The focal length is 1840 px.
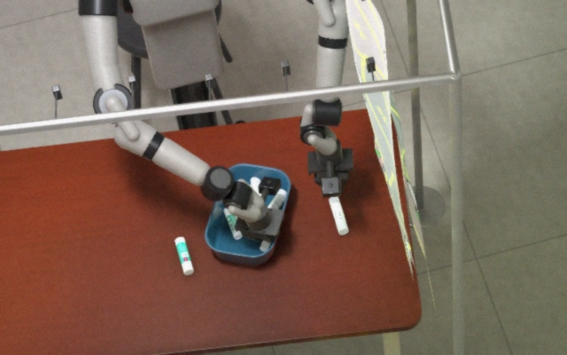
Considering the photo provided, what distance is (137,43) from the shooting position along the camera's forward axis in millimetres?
4928

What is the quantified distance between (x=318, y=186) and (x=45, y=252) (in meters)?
0.65

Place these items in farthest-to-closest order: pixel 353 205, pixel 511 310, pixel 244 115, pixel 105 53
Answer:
pixel 244 115, pixel 511 310, pixel 353 205, pixel 105 53

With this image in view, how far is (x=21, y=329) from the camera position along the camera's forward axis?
4146mm

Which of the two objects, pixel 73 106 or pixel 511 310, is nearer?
pixel 511 310

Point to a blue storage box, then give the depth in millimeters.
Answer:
(224, 242), 4223 millimeters

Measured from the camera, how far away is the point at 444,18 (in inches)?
129.06

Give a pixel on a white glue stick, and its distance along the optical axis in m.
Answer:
(335, 204), 4.231 m

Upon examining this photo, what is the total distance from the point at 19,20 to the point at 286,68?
2.47 m

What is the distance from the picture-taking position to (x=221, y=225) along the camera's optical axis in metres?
4.25

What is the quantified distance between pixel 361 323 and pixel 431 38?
5.102 feet

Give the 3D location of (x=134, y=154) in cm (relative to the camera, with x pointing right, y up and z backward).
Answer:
(-35.6, 5.4, -438.4)

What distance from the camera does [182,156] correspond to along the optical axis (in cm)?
398.8

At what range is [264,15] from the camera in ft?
18.14

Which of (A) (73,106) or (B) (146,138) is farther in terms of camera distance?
(A) (73,106)

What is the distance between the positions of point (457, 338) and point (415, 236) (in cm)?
108.6

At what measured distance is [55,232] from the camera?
4.28m

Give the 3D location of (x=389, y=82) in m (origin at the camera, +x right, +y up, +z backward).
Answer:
(0.185, 0.165, -3.210)

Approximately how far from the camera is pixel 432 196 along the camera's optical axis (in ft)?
16.77
